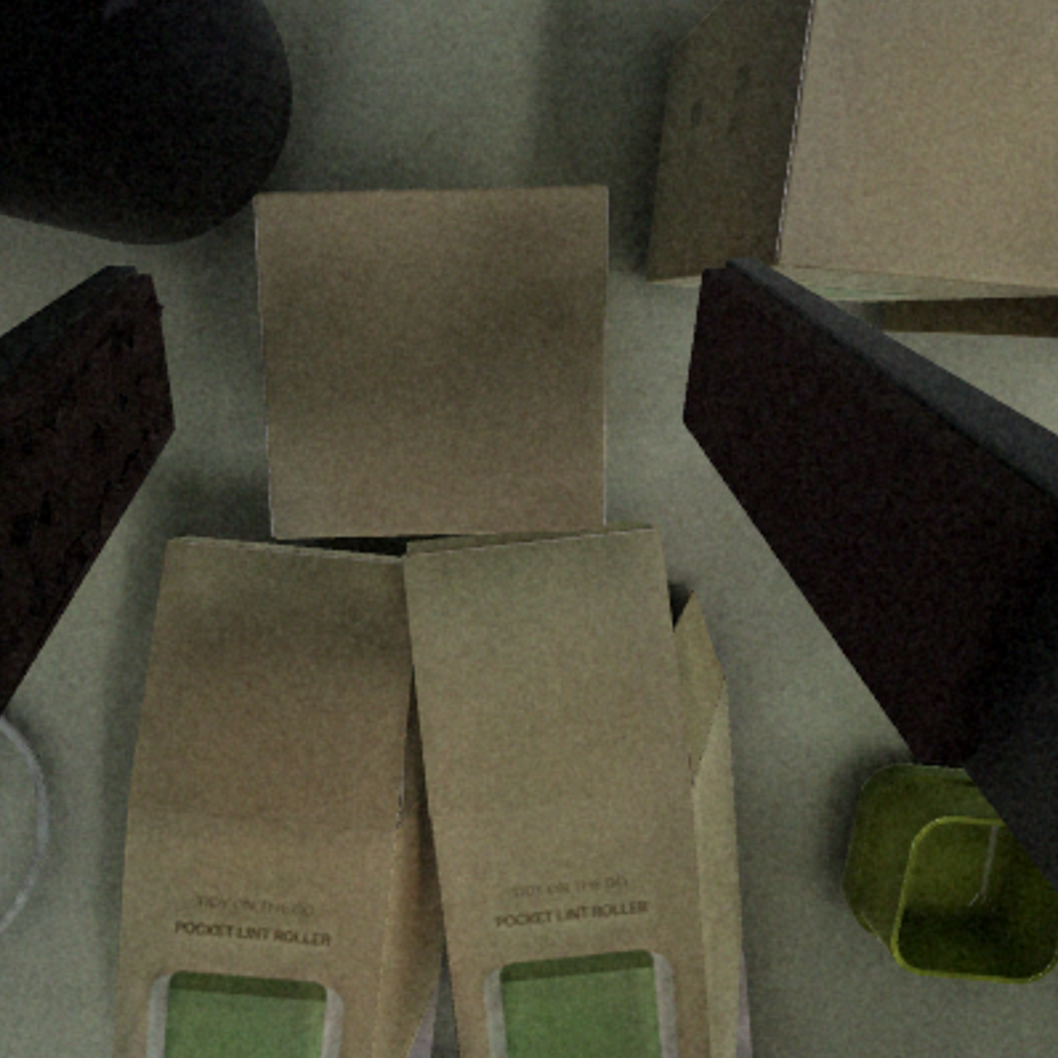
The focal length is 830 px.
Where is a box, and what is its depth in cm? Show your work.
Location: (362, 307)
Edge pixels: (430, 189), (438, 533)
Apparent span = sqrt((438 - 430)**2 + (533 - 189)**2) = 344 px
True span ~ 4.8 cm
Distance = focal length * true span / apparent span = 830 * 4.8 / 344 = 11.6 cm
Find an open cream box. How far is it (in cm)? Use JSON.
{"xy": [267, 870], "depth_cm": 15.2}
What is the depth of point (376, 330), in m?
0.12
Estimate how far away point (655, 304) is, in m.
0.18
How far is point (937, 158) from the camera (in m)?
0.11
